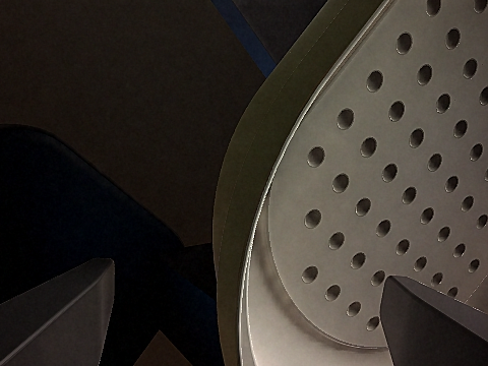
(1) In gripper-forward terms, how far away is the spot at pixel <473, 185> from the tips? Give it in m.
Solution: 0.100
(2) By how much, and which way, is the spot at pixel <320, 120> off to the side of the gripper? Give it in m. Count right as positive.
Solution: 0.026
(3) Before approaching the spot at pixel <478, 19>, how far must I move horizontally and vertically to be lined up? Give it in m. Use signs: + is right and up.
Solution: [0.085, 0.057]
